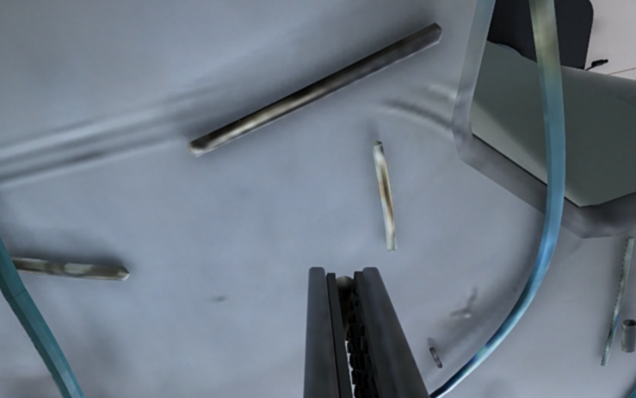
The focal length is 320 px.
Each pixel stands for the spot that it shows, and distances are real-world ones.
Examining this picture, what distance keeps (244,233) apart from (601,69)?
3.236 feet

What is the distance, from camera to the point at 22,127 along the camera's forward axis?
89 mm

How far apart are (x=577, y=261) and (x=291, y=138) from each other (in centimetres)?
11.6

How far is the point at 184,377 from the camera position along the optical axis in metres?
0.152

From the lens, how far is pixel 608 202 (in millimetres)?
123

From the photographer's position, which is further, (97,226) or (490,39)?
(490,39)

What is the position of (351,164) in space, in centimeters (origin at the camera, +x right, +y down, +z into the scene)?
(1.0, -1.1, 10.1)

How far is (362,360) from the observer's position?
2.70 inches

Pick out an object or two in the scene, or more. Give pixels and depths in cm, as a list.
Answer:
- dark grey-brown strip (362, 67): 8.3 cm

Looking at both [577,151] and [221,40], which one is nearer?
[221,40]

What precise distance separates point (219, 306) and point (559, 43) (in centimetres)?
85.9

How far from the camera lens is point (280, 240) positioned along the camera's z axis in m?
0.114

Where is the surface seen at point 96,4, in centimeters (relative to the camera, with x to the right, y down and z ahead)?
(-5.5, -4.8, 7.6)

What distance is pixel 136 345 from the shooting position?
0.457ft

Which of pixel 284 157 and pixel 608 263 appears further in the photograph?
pixel 608 263

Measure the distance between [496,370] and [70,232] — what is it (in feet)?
0.629

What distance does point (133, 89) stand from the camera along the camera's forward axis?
0.086 meters

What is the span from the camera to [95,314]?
0.421 feet
